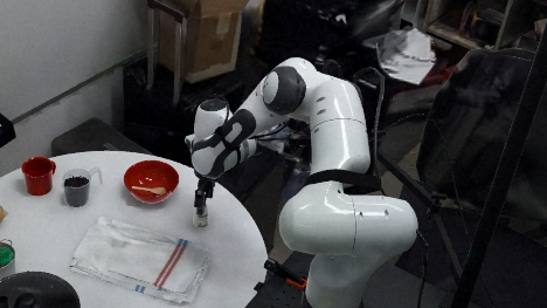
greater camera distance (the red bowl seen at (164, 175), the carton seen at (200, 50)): the carton
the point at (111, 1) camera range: 2.96 m
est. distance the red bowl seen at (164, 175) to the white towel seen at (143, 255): 0.32 m
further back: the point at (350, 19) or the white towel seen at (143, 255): the point at (350, 19)
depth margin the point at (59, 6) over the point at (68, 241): 0.53 m
